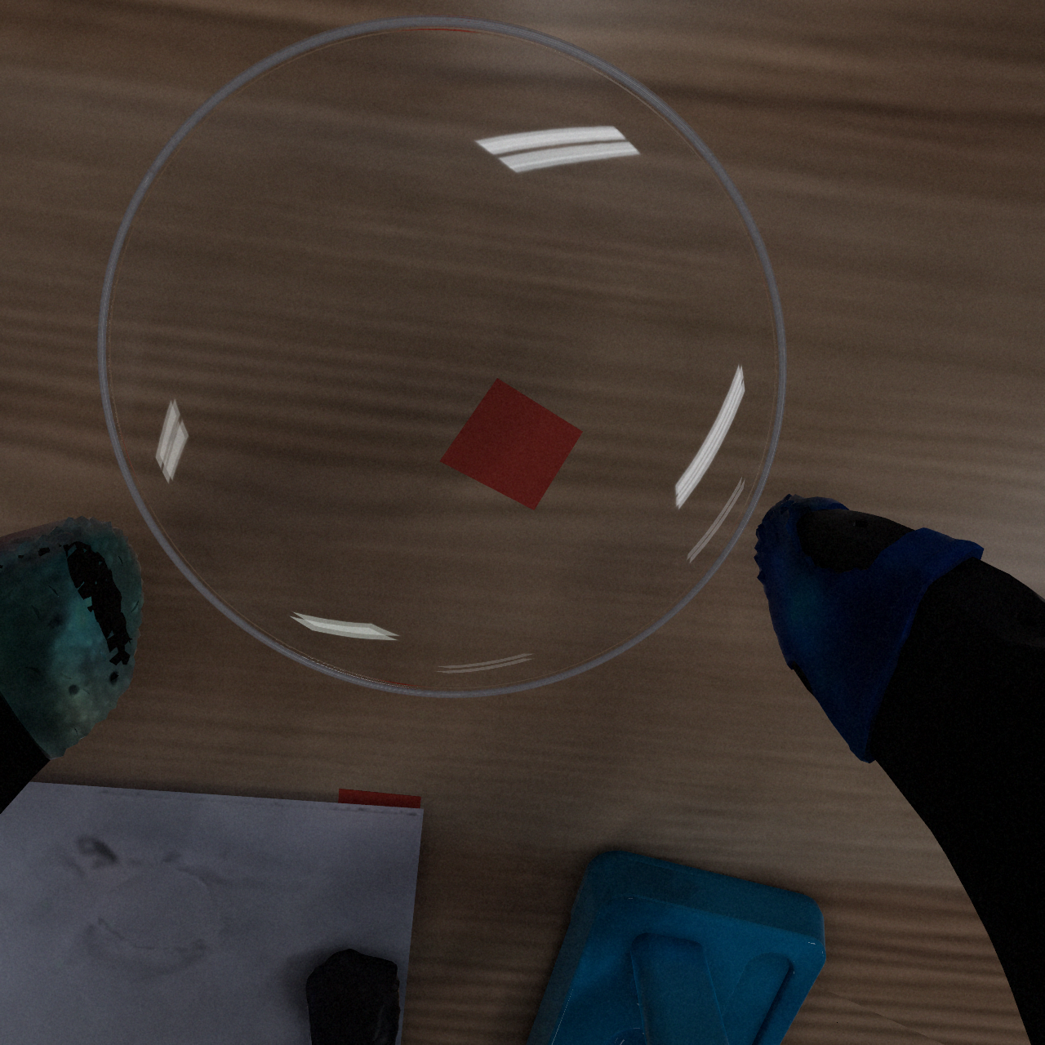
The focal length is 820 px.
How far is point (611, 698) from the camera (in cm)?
17.9
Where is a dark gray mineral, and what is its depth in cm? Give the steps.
Position in the image: (359, 1016)
Endpoints: (306, 996), (399, 996)
Span in pixels = 399 - 306 = 93 px
Physical span ≈ 2.2 cm
Distance = focal length · physical span / span in pixels = 820 · 2.2 / 93 = 19.4 cm
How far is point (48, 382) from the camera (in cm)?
15.4
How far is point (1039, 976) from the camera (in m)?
0.081
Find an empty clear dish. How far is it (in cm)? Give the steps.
Position in the image: (524, 294)
Endpoints: (97, 355), (786, 355)
Span in pixels = 786 - 97 = 689 px
Physical span ≈ 9.4 cm
Distance = focal length · physical span / span in pixels = 820 · 9.4 / 689 = 11.2 cm
